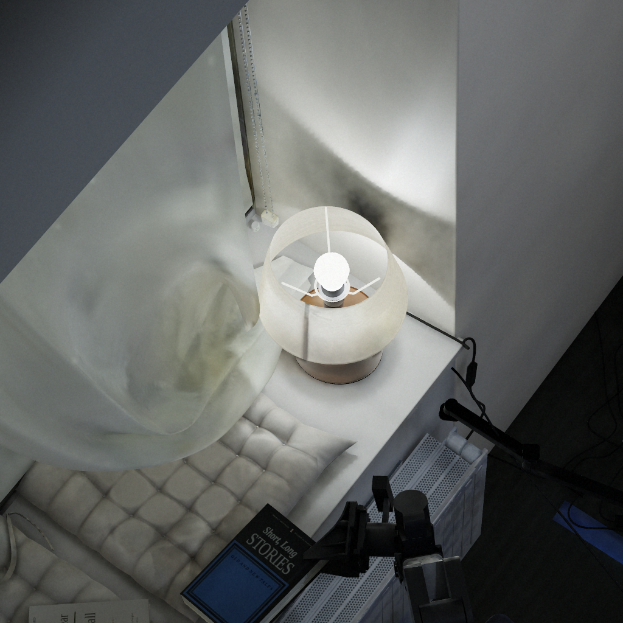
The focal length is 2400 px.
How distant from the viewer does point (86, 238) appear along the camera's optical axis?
11.754ft

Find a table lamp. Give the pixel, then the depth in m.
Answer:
(351, 344), 4.082 m

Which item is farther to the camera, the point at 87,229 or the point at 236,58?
the point at 236,58

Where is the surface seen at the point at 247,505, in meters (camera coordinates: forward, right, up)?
(4.156, -0.111, -0.337)

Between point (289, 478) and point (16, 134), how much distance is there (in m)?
1.813

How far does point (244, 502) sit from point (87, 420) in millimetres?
586

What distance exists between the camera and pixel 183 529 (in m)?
4.138

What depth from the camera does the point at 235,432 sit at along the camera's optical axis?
4.210m

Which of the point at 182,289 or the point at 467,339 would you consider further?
the point at 467,339

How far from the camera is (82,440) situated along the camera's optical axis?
12.052 feet

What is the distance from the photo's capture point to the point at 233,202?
3688 mm

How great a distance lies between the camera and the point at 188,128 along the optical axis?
3406 millimetres

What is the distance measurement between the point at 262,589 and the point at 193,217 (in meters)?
0.666

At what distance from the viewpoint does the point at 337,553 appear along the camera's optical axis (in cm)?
397.9

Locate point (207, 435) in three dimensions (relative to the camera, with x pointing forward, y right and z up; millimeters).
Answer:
(4031, -175, -209)

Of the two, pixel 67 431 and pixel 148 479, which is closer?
pixel 67 431

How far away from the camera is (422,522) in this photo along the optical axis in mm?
3934

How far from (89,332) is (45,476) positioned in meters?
0.518
